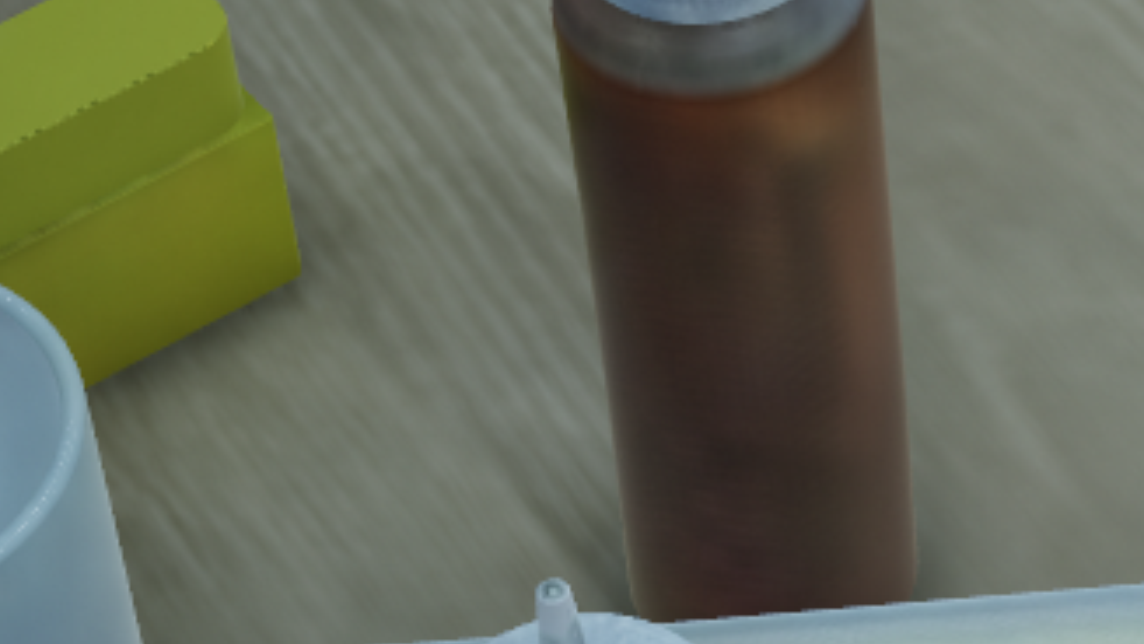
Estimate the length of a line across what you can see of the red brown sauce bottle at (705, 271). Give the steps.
True size ≈ 4.7 cm
Endpoints: (591, 284), (895, 252)
Size in pixels = √((895 - 591)² + (284 - 252)²) = 306 px
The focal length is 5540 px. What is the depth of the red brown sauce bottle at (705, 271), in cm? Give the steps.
Distance from the camera = focal length · true size / size in pixels = 5540 · 4.7 / 306 = 85.1 cm
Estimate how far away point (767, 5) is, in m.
0.810
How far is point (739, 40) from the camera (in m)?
0.812
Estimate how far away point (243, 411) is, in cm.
96.0
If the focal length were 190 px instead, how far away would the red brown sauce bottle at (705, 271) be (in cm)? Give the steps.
Distance from the camera = focal length · true size / size in pixels = 190 · 4.7 / 306 = 2.9 cm
